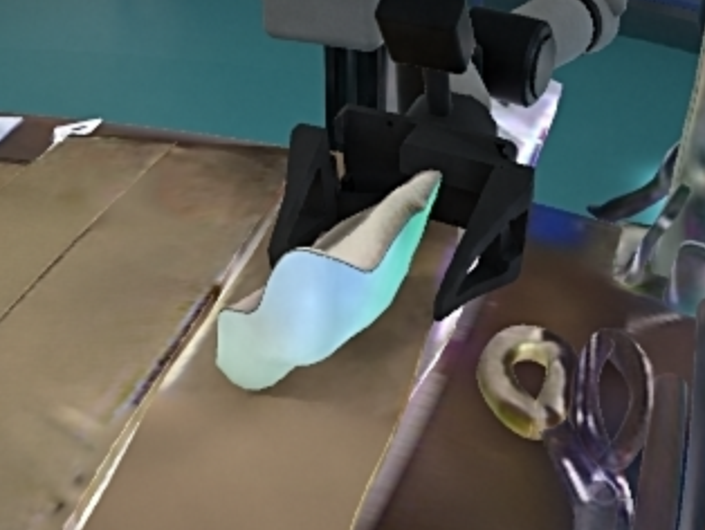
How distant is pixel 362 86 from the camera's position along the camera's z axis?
1107 millimetres

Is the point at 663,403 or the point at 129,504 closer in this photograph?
the point at 129,504

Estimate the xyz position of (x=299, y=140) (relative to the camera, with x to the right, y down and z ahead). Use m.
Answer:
(-0.027, -0.067, 0.397)

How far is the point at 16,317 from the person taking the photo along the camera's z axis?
36.6 cm

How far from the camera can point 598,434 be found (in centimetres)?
31.2

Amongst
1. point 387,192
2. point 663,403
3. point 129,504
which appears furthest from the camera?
point 387,192

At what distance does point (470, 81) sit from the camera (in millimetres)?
434

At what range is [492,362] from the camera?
0.349 m

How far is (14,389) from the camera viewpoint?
1.054ft

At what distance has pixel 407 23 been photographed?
0.345m

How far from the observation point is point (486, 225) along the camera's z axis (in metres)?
0.351

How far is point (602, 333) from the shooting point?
0.368 metres

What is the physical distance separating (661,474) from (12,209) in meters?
0.413

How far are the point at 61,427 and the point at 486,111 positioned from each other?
29.0 cm

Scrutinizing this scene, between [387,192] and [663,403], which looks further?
[387,192]

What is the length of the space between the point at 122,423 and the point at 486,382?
166 millimetres

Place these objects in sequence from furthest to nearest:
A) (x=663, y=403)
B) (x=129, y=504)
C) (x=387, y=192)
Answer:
(x=387, y=192), (x=663, y=403), (x=129, y=504)

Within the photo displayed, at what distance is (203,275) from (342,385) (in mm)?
112

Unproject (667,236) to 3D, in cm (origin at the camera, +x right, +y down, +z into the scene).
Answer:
(18.5, -2.0, 41.3)

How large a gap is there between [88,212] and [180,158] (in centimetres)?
8.7

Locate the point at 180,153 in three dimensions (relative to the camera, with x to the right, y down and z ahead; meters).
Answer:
(-0.121, -0.081, 0.521)
